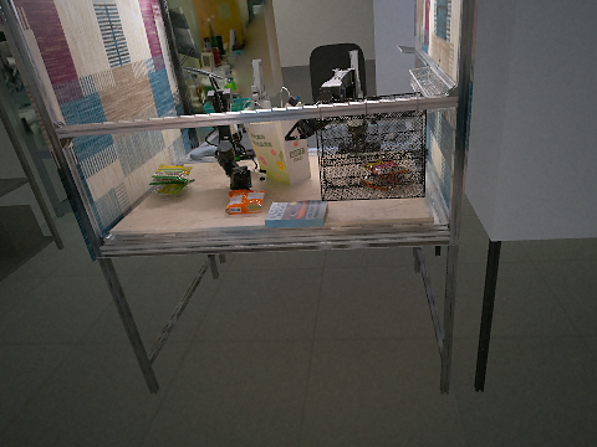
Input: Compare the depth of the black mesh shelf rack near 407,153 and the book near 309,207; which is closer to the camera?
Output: The black mesh shelf rack
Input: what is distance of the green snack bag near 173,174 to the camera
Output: 1.71 m
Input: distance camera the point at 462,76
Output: 1.08 m
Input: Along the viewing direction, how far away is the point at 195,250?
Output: 1.45 m
